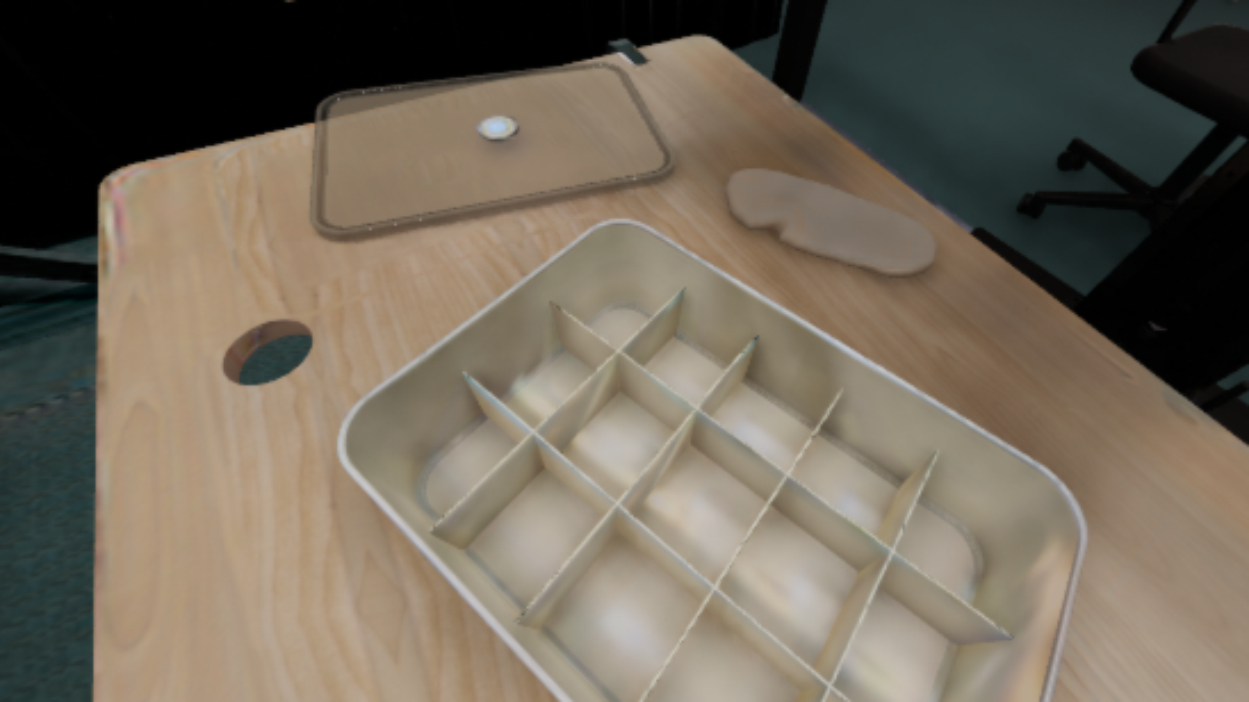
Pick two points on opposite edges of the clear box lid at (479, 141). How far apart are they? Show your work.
Actual size ≈ 30.3 cm
Edges: (312, 173), (649, 109)
Size in pixels = sqrt((649 - 312)^2 + (173 - 109)^2) = 343 px
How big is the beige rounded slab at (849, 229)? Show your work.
Actual size ≈ 18.3 cm
Edges: (725, 188), (934, 258)
Size in pixels = sqrt((934 - 725)^2 + (258 - 188)^2) = 220 px
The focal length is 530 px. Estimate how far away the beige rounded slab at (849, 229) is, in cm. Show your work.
Depth = focal length * actual size / size in pixels = 530 * 18.3 / 220 = 44.1 cm
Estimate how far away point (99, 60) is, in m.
1.035
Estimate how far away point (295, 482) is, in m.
0.293
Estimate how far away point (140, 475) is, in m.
0.289
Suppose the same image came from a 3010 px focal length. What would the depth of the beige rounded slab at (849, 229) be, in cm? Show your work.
Depth = focal length * actual size / size in pixels = 3010 * 18.3 / 220 = 250.4 cm
